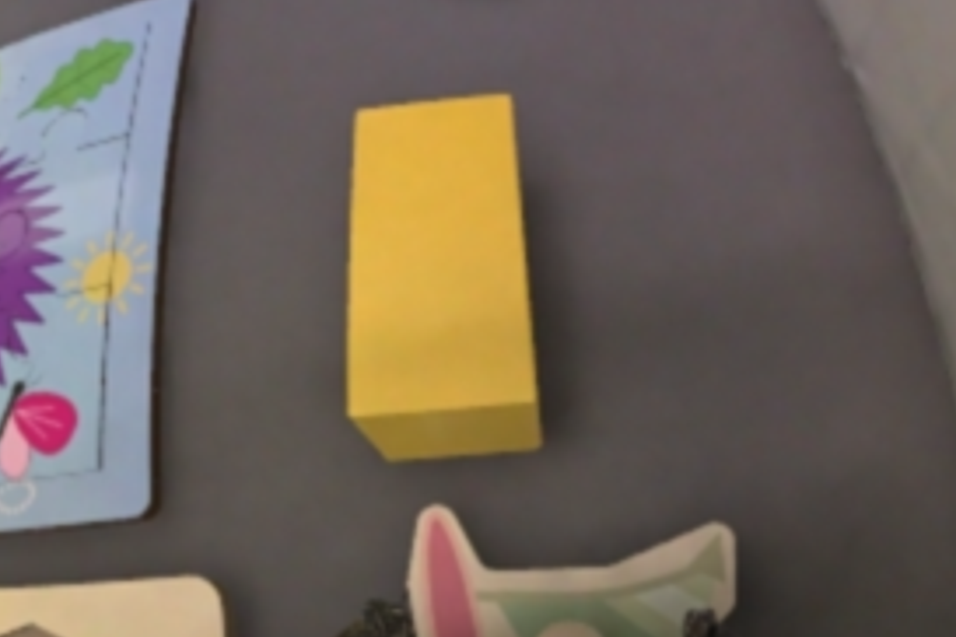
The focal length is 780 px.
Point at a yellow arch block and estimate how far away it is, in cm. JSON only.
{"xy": [460, 201], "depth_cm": 12.6}
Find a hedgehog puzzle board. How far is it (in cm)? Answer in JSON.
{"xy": [162, 68], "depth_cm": 16.9}
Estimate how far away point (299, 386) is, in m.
0.145
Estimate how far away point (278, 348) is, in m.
0.148
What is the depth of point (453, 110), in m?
0.132
